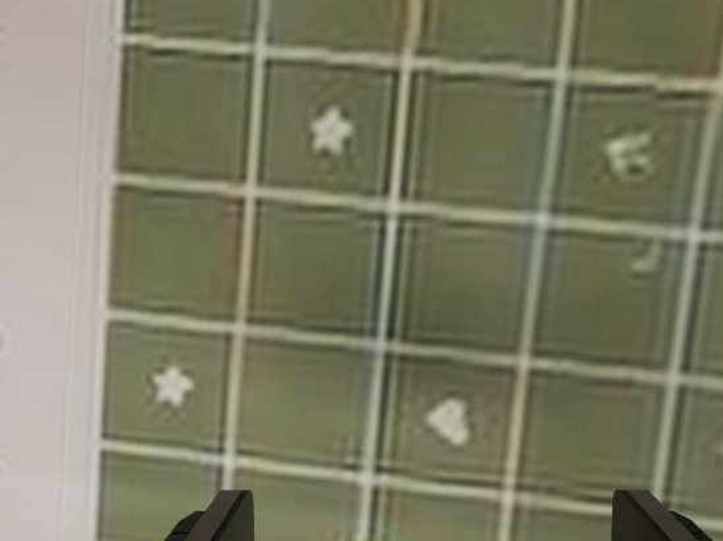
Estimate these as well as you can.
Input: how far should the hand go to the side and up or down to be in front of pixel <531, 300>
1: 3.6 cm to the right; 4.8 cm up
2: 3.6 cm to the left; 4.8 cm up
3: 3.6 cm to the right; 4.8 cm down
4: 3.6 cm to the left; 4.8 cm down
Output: 1
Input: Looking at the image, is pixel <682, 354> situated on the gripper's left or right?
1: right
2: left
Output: 1
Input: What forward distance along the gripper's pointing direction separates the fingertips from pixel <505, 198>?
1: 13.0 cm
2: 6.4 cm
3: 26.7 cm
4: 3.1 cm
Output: 2
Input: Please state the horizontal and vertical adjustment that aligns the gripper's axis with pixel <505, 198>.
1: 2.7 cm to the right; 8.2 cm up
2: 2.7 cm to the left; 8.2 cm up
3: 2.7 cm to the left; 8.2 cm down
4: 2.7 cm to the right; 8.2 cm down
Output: 1
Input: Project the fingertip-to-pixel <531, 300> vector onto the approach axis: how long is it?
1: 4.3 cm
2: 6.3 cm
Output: 2
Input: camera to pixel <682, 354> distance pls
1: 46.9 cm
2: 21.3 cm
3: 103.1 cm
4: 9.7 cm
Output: 2
